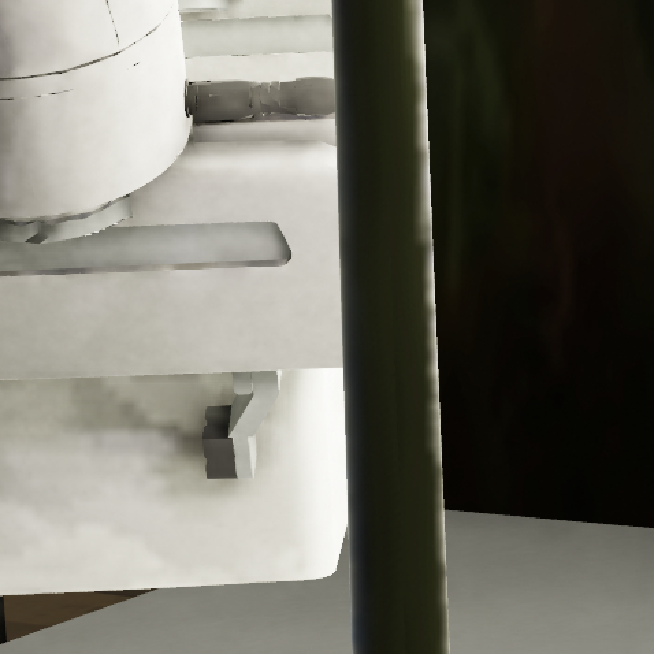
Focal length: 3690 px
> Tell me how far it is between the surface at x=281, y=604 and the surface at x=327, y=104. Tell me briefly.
Roughly 78.4 cm in a straight line.
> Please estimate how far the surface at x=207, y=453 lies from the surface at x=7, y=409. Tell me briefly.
Best guess: 6.9 cm.
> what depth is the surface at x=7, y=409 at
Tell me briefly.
The depth is 115.8 cm.
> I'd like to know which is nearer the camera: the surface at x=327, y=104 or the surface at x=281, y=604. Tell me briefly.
The surface at x=327, y=104 is closest.
